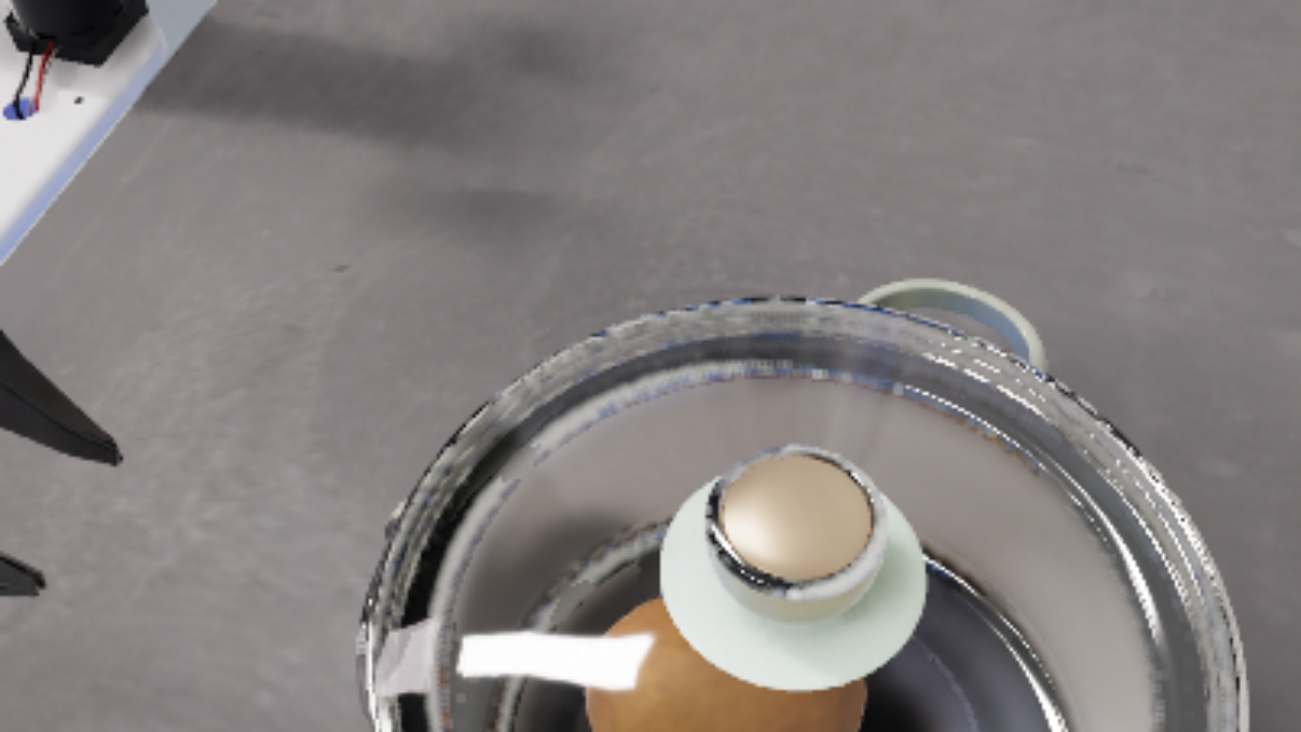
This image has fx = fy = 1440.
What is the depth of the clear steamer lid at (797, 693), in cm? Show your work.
Actual size ≈ 23.2 cm
Endpoints: (366, 693), (1245, 693)
Size in pixels = 1245 − 366 = 879 px
Distance = focal length × actual size ÷ size in pixels = 1440 × 23.2 ÷ 879 = 38.0 cm
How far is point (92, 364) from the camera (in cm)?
67.2
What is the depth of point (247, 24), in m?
0.833
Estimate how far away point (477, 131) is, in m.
0.756
